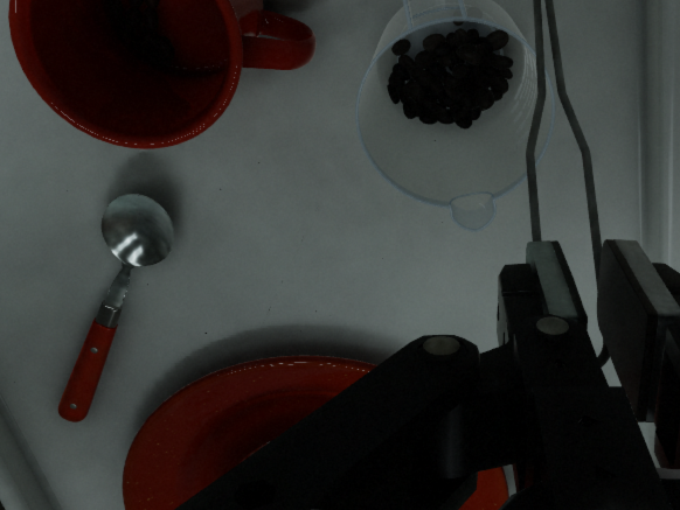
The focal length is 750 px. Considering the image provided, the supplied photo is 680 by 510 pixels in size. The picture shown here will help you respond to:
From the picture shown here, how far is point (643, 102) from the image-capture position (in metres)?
0.38

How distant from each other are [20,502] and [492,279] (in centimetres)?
35.0

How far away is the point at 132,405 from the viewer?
519 mm

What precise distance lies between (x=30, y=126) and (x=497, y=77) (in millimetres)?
248

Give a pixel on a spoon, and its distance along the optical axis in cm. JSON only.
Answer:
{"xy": [140, 231], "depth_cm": 44.6}

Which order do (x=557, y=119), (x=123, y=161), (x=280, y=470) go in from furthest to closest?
(x=123, y=161) → (x=557, y=119) → (x=280, y=470)

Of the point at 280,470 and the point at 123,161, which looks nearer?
the point at 280,470

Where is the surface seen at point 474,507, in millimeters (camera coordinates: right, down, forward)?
(93, 172, 518)

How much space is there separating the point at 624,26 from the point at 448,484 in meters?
0.31

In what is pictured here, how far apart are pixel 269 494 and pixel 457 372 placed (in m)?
0.03

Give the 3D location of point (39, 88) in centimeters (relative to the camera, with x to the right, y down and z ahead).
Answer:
(-12.1, -6.9, 32.1)

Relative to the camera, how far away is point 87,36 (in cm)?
35.9

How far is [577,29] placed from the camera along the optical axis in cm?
36.1

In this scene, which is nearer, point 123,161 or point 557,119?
point 557,119

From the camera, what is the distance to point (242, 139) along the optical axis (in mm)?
412

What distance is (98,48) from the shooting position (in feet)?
1.20

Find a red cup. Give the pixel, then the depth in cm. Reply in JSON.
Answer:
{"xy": [210, 12], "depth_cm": 37.5}

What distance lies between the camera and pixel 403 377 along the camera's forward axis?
0.11 m

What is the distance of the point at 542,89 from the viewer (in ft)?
0.61
